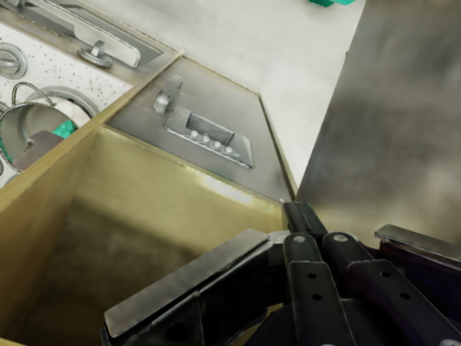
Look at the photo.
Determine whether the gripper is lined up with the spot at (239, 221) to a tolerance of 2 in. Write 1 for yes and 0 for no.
0
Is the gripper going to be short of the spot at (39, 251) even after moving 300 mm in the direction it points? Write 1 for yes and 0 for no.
0
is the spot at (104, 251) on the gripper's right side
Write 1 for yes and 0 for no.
0
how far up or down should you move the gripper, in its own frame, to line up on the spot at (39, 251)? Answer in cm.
11.1 cm down
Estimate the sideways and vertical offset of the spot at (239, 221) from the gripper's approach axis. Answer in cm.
1.9 cm left / 10.6 cm down
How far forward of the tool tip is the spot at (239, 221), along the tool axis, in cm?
Approximately 22.6 cm
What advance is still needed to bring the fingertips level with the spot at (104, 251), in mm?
Approximately 235 mm
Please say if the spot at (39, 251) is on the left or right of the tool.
Left
